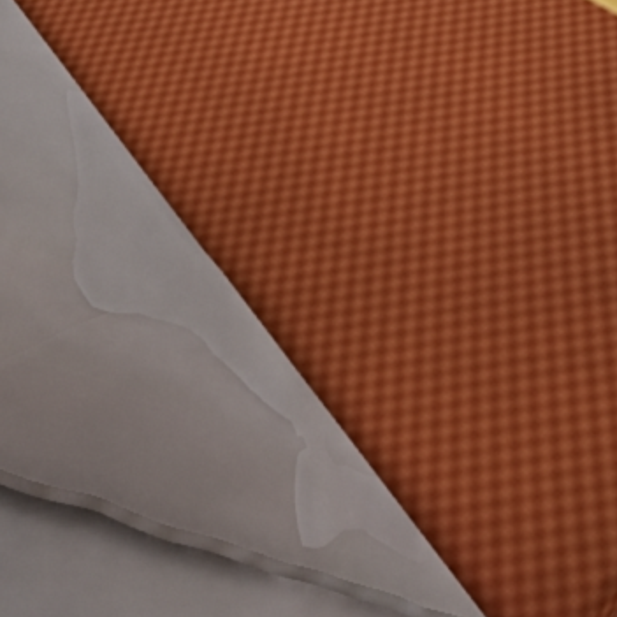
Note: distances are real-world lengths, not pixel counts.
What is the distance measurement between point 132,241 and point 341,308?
0.228 feet

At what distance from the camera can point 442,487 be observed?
8.29 inches

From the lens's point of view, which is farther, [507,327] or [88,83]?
[88,83]

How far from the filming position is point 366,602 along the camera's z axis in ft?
0.635

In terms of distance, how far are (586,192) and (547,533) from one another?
117 millimetres

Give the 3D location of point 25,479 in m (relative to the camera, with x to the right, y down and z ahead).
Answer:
(-0.072, 0.044, 0.214)

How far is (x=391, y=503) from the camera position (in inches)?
8.15

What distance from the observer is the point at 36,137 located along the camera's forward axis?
0.291m

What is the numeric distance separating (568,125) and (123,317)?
161 mm

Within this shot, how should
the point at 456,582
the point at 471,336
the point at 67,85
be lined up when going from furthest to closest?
1. the point at 67,85
2. the point at 471,336
3. the point at 456,582

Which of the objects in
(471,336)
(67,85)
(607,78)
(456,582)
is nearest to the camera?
(456,582)

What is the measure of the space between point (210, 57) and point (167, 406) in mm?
148

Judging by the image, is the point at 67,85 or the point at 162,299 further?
the point at 67,85

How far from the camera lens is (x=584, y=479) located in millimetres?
207

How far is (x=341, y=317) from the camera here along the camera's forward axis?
0.244 m

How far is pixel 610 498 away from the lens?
203 mm

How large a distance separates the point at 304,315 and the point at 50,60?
0.146 m

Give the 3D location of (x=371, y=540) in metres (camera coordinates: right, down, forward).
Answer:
(0.016, 0.059, 0.202)

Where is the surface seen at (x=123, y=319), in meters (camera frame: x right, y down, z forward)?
(-0.053, 0.004, 0.246)

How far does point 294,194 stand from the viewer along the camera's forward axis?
27.3 cm

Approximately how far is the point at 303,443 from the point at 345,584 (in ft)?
0.133

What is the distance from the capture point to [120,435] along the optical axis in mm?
223

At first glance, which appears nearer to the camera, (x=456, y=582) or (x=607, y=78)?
(x=456, y=582)
